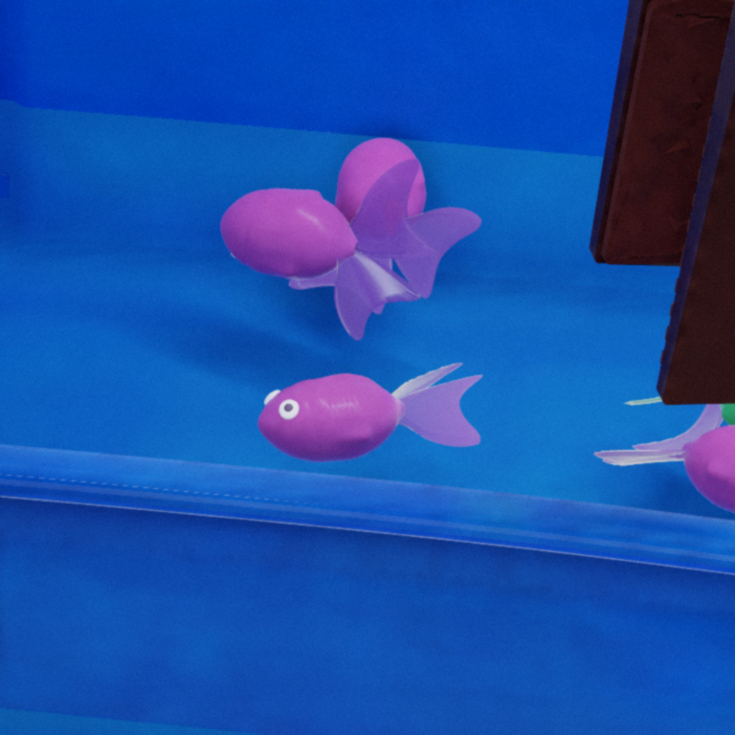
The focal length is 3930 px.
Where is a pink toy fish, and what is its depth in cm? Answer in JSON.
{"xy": [347, 424], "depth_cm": 68.0}
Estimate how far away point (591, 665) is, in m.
0.599
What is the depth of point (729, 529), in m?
0.571
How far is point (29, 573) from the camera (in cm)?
60.7
